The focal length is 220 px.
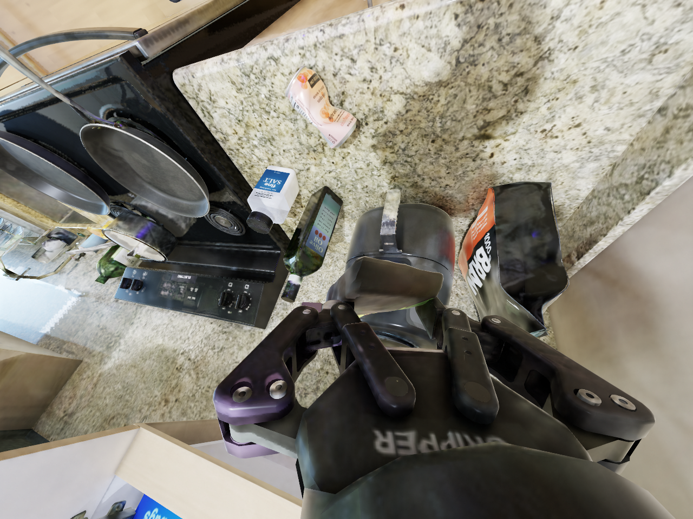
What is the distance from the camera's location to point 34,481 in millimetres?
271

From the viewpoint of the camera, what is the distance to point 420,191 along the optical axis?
0.53 metres

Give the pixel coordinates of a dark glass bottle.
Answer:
[308, 243]

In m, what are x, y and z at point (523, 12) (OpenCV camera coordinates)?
(0.217, -0.303, 0.272)

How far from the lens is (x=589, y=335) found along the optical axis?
1.454 ft

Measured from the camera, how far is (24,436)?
2.525 ft

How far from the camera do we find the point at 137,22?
1.16 metres

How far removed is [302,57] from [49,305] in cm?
177.2

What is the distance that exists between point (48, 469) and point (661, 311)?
84.7 cm

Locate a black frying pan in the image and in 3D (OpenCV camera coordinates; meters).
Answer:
[122,161], at (-0.590, -0.257, 0.584)

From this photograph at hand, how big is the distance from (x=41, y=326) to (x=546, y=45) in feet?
6.59

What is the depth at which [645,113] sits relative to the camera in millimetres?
324

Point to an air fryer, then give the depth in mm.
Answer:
(386, 224), 451 mm

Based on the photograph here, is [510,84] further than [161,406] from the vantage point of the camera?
No

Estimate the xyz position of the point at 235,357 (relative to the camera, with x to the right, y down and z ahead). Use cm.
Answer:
(-37.1, 32.8, 74.1)

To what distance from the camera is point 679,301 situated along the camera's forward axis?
0.29m

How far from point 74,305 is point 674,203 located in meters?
2.00

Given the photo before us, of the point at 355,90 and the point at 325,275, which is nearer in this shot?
the point at 355,90

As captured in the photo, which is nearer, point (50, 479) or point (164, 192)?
point (50, 479)

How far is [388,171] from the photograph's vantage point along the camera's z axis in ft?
1.66
